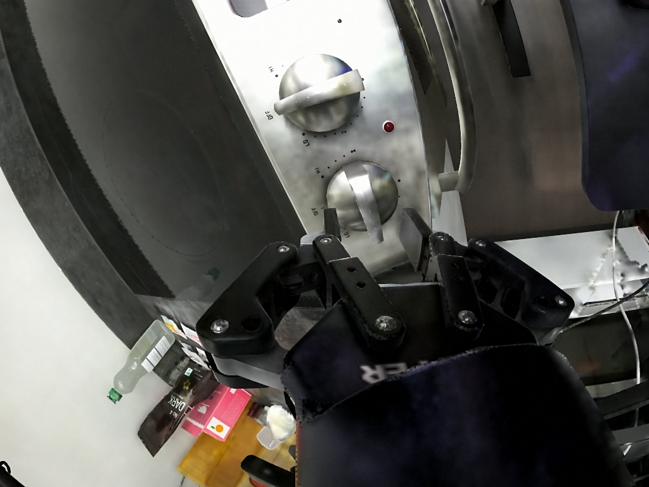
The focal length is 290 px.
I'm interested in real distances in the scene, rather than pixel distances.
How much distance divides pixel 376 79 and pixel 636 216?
1307 mm

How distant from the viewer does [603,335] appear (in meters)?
0.553

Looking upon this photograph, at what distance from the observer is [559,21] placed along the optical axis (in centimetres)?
52.9

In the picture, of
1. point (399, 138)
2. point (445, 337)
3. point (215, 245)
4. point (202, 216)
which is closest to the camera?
point (445, 337)

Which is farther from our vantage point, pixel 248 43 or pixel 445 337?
pixel 248 43

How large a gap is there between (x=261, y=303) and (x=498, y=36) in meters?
1.074

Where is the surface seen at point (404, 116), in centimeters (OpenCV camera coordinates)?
(5.6, -8.8, 18.7)

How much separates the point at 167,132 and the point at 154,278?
30.1 cm

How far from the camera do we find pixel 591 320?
614 millimetres

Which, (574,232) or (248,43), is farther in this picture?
(574,232)

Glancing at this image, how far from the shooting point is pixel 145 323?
601 mm

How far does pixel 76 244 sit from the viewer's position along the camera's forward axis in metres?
0.474

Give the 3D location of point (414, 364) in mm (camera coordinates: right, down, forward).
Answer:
(24, 32, 71)

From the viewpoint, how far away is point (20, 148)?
1.153 ft

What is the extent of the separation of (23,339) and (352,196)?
2.291 feet

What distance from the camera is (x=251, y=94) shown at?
17.4 centimetres

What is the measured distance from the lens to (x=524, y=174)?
3.002 ft
